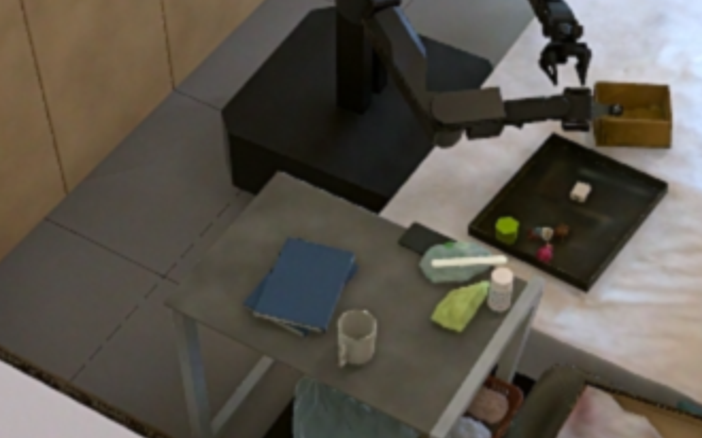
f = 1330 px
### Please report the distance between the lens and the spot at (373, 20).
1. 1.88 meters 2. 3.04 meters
2. 3.04 meters

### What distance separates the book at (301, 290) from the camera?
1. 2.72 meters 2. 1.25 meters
1. 2.72 meters

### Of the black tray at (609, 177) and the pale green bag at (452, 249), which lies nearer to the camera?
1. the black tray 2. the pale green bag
2. the pale green bag

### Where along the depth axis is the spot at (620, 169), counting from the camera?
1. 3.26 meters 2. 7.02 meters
1. 3.26 meters

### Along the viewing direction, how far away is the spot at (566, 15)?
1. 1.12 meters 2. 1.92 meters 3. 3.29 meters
3. 3.29 meters

